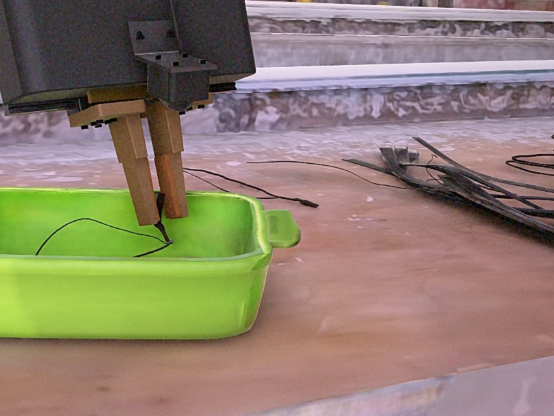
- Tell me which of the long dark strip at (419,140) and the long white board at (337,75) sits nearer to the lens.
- the long dark strip
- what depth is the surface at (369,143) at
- 31.6 inches
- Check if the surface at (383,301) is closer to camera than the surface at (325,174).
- yes
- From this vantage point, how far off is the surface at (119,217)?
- 19.1 inches
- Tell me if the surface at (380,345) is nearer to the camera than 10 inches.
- no
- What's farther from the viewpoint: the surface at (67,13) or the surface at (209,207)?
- the surface at (209,207)
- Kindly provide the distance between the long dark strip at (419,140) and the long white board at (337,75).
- 6.5 inches
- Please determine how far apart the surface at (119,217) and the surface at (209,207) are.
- 2.1 inches
